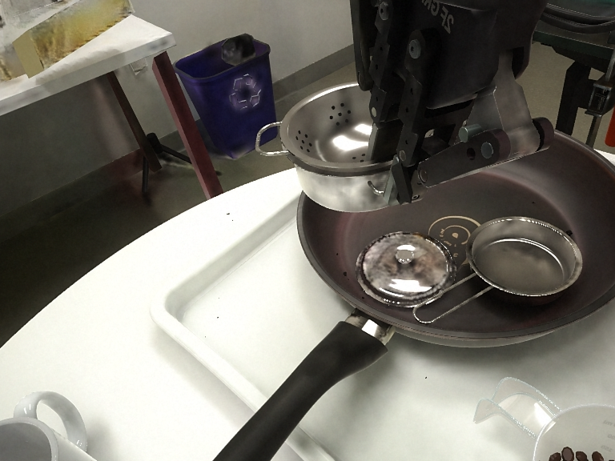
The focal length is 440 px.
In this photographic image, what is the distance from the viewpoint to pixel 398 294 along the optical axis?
15.76 inches

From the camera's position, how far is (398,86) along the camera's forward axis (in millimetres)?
208

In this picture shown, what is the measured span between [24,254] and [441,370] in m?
1.787

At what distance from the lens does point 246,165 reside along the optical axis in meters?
1.903

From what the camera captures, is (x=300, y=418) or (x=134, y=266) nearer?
(x=300, y=418)

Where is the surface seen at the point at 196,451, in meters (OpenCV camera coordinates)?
(-0.085, 0.171, 0.350)

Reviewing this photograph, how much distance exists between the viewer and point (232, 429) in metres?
0.357

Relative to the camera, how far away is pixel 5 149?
1.666 meters

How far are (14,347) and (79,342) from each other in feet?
0.224

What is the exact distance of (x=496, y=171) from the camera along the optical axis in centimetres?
51.2

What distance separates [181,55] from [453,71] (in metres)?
1.943

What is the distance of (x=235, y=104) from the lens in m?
1.775

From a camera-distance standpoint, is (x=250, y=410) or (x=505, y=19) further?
(x=250, y=410)

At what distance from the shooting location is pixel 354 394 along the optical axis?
0.356 m

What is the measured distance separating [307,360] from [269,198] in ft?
0.956

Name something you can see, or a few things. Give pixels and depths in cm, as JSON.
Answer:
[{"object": "small steel pan", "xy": [521, 246], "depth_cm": 42.6}, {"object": "domed lid", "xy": [407, 281], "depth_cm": 40.6}, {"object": "colander", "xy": [315, 130], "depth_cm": 31.5}]

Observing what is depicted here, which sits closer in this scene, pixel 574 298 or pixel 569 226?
pixel 574 298

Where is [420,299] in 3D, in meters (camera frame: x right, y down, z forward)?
(0.102, 0.063, 0.397)
